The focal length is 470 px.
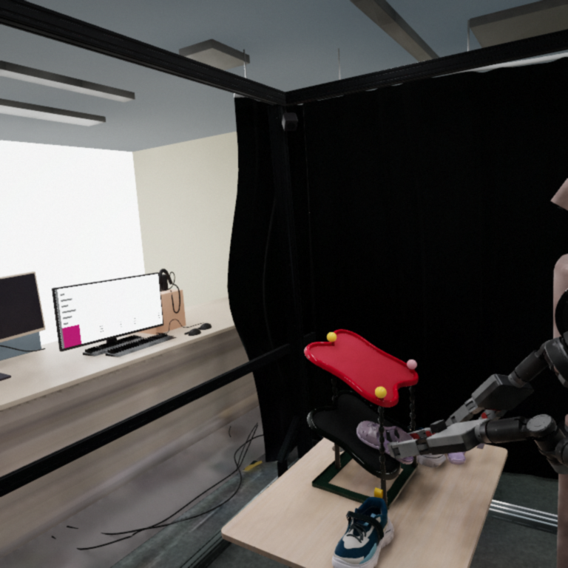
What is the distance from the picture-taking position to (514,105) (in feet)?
7.474

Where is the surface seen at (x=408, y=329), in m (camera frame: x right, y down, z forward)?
(0.677, 0.247, 2.576)

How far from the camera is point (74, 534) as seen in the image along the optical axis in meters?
2.289

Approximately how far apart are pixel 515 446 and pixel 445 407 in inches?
15.88

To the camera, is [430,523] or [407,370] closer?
[430,523]

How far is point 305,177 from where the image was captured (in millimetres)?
2812

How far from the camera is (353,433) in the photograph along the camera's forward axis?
1.437 m

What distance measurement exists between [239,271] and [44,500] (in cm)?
148.8

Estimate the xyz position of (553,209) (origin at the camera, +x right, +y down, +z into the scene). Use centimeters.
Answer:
(128.6, -35.4, 226.1)

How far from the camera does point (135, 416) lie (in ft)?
5.826

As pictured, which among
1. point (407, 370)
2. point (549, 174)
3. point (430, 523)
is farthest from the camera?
point (549, 174)

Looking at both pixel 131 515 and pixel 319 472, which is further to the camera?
pixel 131 515

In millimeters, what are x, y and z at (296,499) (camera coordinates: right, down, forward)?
(38, 635, 1397)

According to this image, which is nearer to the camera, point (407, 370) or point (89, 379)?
point (407, 370)

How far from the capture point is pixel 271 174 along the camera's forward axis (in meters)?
2.670

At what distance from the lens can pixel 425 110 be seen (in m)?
2.360

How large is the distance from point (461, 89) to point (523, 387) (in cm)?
155.5

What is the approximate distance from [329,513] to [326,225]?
1728 mm

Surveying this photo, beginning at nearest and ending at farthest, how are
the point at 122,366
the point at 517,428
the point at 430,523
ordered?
1. the point at 517,428
2. the point at 430,523
3. the point at 122,366

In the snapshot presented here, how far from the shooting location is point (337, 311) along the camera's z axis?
2.815 m

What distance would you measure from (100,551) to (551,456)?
198.9 centimetres

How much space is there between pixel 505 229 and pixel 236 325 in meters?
1.520

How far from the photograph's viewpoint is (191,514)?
2391 mm
